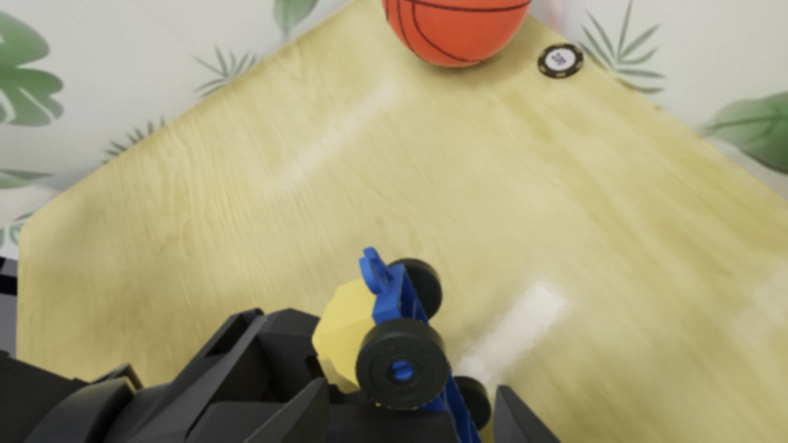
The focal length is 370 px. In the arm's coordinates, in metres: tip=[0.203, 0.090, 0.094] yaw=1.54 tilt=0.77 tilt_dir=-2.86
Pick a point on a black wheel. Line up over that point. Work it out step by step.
Black wheel: at (380, 355)
Spot straight below the gripper: (422, 397)
Offset right in the image ≈ -0.009 m
Offset up in the image ≈ 0.011 m
Image right, in the arm's axes = (cos(yaw), sin(yaw)) = (cos(1.54), sin(1.54)) = (0.031, 1.000)
Image up, in the arm's axes = (-sin(yaw), cos(yaw)) = (-1.000, 0.031)
Move = offset right · image right + offset up · image up = -0.009 · (0.031, 1.000) + 0.011 · (-1.000, 0.031) = (-0.011, -0.009) m
New position = tip + move = (0.203, 0.090) + (-0.011, -0.009) = (0.192, 0.081) m
Distance to move = √((-0.011)² + (-0.009)²) = 0.014 m
Lined up to begin with (within 0.02 m)? 0.014 < 0.02, so yes
